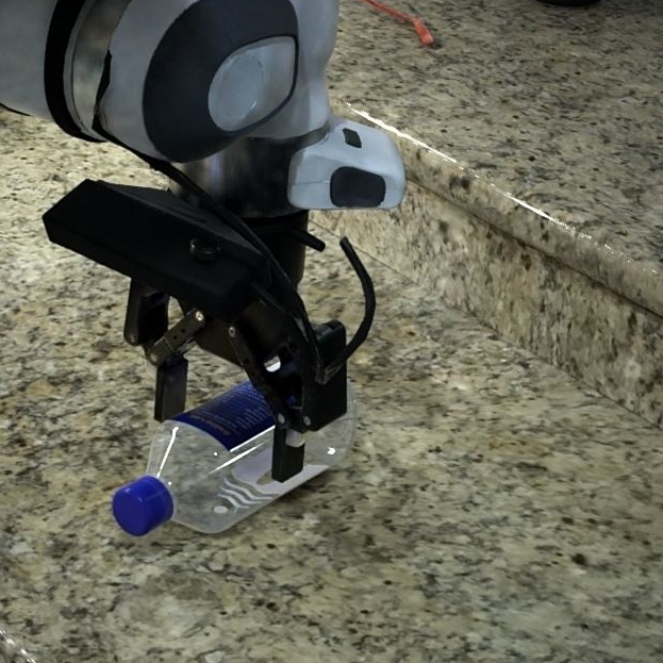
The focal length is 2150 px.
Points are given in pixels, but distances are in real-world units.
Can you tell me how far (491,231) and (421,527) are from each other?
0.29 m

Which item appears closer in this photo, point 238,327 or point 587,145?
point 238,327

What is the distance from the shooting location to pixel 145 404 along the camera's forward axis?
141.0cm

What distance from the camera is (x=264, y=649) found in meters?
1.19

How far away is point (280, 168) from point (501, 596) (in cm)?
28.5

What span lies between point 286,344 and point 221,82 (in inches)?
7.90

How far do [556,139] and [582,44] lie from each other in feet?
0.68

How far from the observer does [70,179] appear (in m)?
1.71

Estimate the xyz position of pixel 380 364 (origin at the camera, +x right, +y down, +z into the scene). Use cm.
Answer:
(3.4, 2.3, 148.1)

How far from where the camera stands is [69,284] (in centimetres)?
155.3

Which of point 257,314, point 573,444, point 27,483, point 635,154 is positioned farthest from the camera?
point 635,154

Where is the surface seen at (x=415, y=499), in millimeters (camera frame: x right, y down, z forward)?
(52, 104, 1332)

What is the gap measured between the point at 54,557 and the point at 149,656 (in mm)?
108

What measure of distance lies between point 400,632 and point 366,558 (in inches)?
2.93

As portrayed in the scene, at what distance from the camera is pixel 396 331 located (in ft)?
5.00

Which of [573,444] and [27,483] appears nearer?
[27,483]

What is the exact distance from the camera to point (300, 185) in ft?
3.83

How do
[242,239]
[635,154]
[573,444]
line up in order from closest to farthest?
[242,239], [573,444], [635,154]

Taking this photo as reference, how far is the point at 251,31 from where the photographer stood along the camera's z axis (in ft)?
3.49

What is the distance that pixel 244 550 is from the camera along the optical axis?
4.163ft

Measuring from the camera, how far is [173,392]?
1.30 m

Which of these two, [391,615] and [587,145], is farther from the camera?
[587,145]

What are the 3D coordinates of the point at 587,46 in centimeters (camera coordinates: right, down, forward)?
(20.6, -22.9, 173.1)
